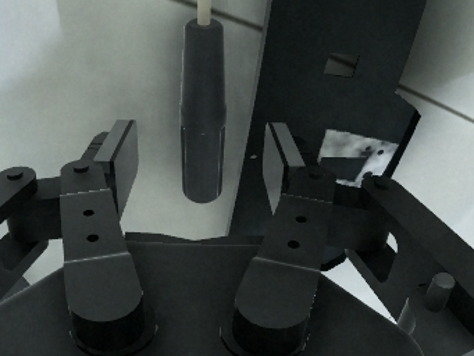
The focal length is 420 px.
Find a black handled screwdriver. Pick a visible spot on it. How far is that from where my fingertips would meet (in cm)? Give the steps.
Where the fingertips would meet: at (200, 149), depth ≈ 15.4 cm
Black handled screwdriver: at (196, 181), depth ≈ 16.9 cm
Forward = object depth - fingertip depth = 16.9 - 15.4 = 1.5 cm
Right of the fingertips ≈ -0.1 cm
Down from the fingertips ≈ 1.4 cm
Distance = √(forward² + right² + down²) = √(1.5² + (-0.1)² + 1.4²) = 2.1 cm
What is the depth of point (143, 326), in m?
0.062
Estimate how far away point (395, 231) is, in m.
0.090
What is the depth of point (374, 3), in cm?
14.0
